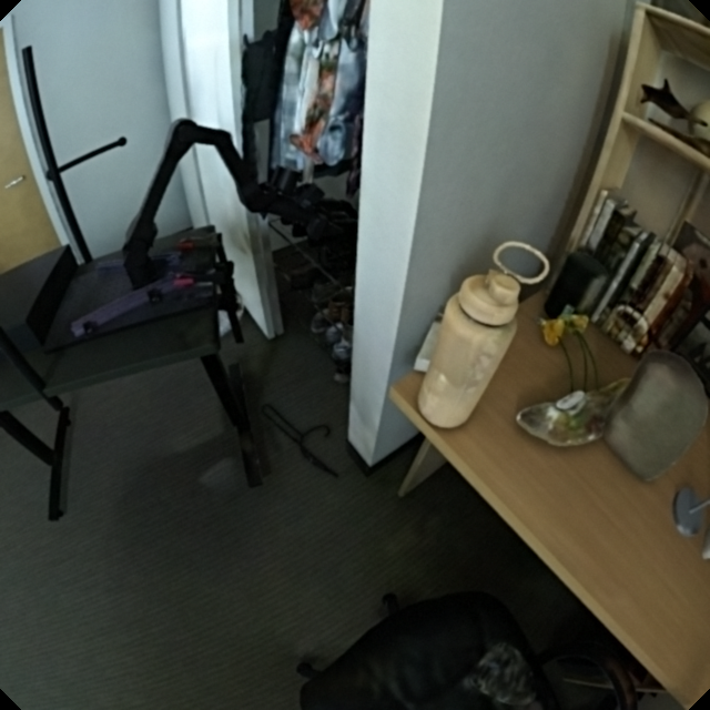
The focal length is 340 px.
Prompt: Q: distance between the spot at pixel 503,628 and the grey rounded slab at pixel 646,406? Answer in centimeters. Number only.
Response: 52.9

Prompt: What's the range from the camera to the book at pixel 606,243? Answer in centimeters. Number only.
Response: 58.6

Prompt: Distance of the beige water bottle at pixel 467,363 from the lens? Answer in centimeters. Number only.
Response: 38.2

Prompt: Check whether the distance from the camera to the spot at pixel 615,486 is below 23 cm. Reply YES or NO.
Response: NO

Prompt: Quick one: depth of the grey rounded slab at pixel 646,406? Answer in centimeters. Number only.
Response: 38.4

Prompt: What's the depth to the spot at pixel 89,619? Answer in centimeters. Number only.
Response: 69.0

